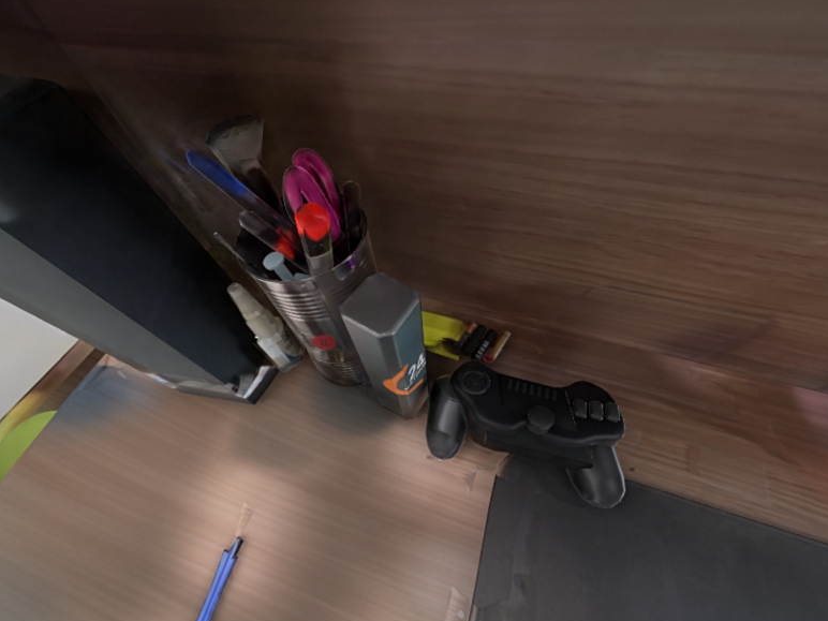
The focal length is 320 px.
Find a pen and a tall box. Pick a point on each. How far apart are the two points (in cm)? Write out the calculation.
Pen: pixel (261, 225), depth ≈ 17.7 cm
Tall box: pixel (386, 349), depth ≈ 18.2 cm
Offset in the image plane ≈ 9.6 cm
Depth offset = 18.2 - 17.7 = 0.5 cm
Total distance = sqrt(offset in the image plane^2 + depth offset^2) = sqrt(9.6^2 + 0.5^2) = 9.6 cm
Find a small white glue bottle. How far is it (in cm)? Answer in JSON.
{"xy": [282, 341], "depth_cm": 30.1}
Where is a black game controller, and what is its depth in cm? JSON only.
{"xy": [580, 430], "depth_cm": 23.6}
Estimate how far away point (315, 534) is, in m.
0.258
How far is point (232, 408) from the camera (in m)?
0.319
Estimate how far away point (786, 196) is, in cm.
18.1
